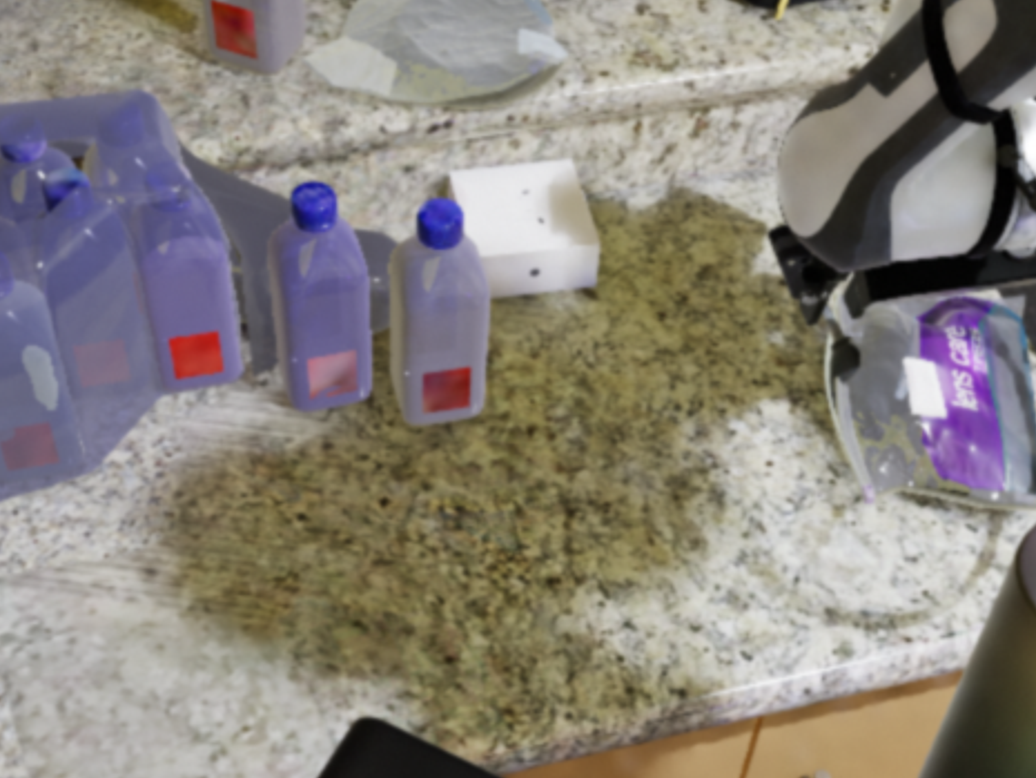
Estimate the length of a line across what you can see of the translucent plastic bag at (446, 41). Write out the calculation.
Actual span ≈ 17.4 cm
Opposite edges: (338, 36), (561, 48)
Span in the image = √((561 − 338)² + (48 − 36)²) = 223 px
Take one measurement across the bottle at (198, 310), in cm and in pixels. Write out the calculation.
Actual span ≈ 5.7 cm
Opposite edges: (149, 319), (233, 305)
Span in the image = √((233 − 149)² + (319 − 305)²) = 85 px
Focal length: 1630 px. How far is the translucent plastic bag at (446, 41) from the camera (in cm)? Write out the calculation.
Depth = focal length × actual span / span in the image = 1630 × 17.4 / 223 = 127.2 cm
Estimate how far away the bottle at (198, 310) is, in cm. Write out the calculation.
Depth = focal length × actual span / span in the image = 1630 × 5.7 / 85 = 109.3 cm
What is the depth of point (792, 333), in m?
1.25
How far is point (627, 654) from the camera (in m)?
1.05
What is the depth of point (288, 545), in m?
1.09
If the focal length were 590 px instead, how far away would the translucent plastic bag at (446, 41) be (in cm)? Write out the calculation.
Depth = focal length × actual span / span in the image = 590 × 17.4 / 223 = 46.0 cm
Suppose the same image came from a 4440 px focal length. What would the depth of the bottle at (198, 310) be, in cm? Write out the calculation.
Depth = focal length × actual span / span in the image = 4440 × 5.7 / 85 = 297.7 cm
